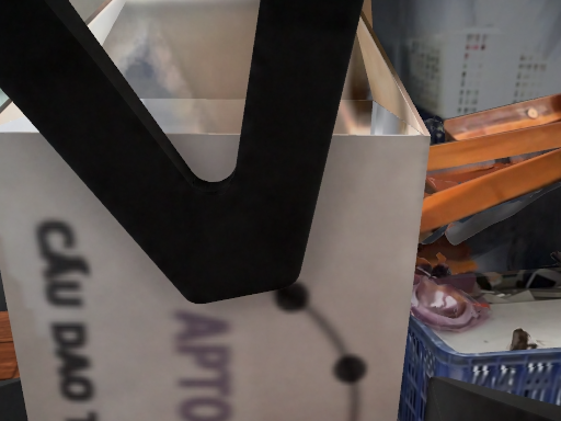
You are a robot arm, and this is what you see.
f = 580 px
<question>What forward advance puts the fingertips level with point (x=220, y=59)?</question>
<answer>Roughly 13 millimetres.</answer>
